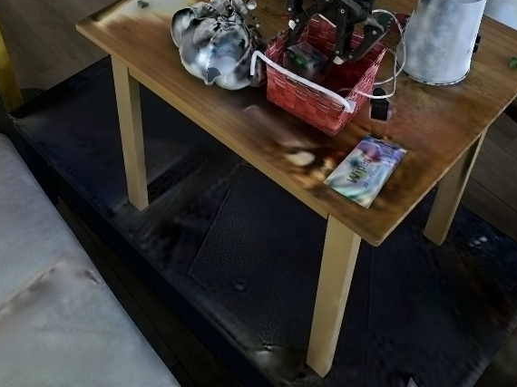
Prompt: How far does the crumpled bag at 212,31 lie from the point of view of this shot?
Response: 88.4cm

Prompt: How far does the colourful plastic packet lie from the point of view of this shot?
Response: 81.6cm

Prompt: How far does the bucket lie from the point of view of this shot?
Response: 86.2cm

Prompt: Estimate, in the real 3D scene, the distance from the colourful plastic packet at 375,153 to the crumpled bag at 212,31.
Response: 28.7cm

Prompt: Can you estimate how wide the colourful plastic packet actually is?
Response: 5.9cm

